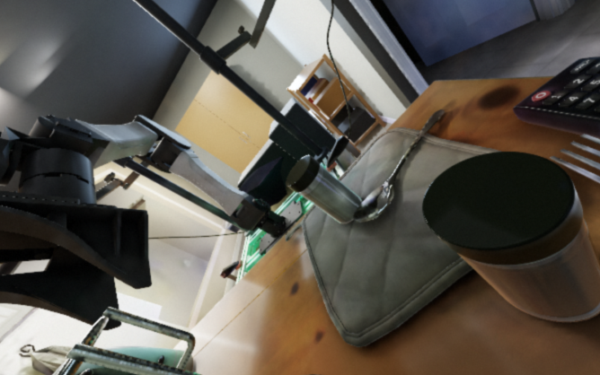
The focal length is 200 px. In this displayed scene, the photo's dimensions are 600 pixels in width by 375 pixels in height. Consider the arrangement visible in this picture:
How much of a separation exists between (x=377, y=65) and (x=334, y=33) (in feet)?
1.218

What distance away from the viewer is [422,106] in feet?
0.930

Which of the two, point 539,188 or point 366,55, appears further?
point 366,55

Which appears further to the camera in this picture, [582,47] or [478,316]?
[582,47]

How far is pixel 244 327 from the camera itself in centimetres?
31.4

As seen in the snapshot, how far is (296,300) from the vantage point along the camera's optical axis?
10.11 inches

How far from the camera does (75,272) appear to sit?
21.6 cm

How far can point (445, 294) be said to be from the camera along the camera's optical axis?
0.143m

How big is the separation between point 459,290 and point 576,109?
136 millimetres

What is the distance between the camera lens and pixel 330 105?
1906 millimetres

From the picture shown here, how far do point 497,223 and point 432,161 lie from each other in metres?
0.153

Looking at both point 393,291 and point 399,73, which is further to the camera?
point 399,73

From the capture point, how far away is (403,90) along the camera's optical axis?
4.194 ft

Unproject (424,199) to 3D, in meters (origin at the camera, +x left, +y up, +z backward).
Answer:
(-0.060, -0.006, -0.095)

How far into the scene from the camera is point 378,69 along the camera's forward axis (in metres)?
1.269

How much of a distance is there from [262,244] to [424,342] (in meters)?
0.539

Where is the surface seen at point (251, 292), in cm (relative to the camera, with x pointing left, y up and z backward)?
(8.5, -18.9, -35.6)

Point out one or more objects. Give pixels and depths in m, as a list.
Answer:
- jar (340,204): 0.233 m
- fork (588,174): 0.113 m
- metal spoon (361,215): 0.224 m
